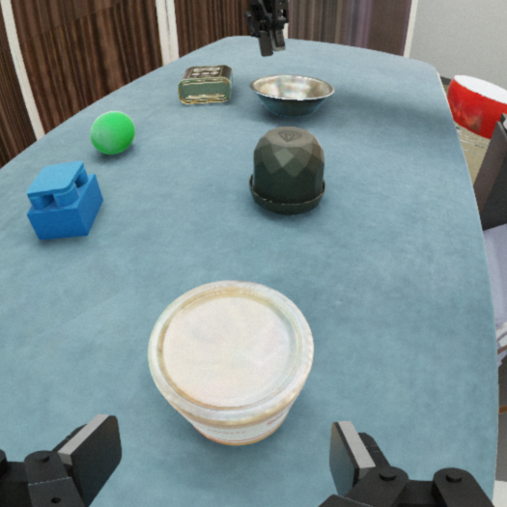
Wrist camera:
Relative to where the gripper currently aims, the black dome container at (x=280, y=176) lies 3.3 cm to the right and 15.2 cm up.
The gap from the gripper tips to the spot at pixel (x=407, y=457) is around 13.8 cm.
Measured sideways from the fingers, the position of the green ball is 18.1 cm to the left.
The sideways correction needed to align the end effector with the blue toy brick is 18.2 cm to the left.
